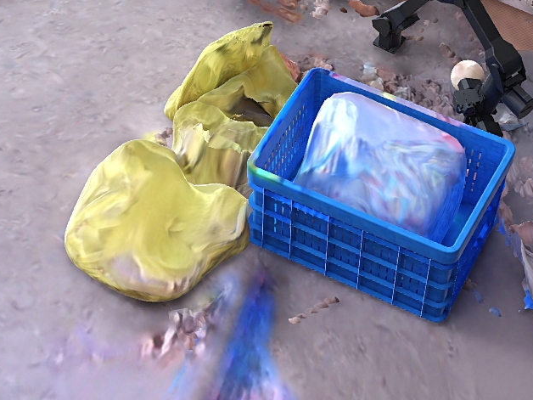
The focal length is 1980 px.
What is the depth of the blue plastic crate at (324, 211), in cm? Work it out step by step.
Physical span ~ 57.1 cm
Edge pixels: (261, 139), (486, 238)
Span in pixels = sqrt((486 - 261)**2 + (238 - 139)**2) = 246 px
Depth = focal length * physical span / span in pixels = 1980 * 57.1 / 246 = 459.6 cm
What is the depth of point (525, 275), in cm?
452.2
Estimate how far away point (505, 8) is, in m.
5.171
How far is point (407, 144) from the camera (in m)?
4.466
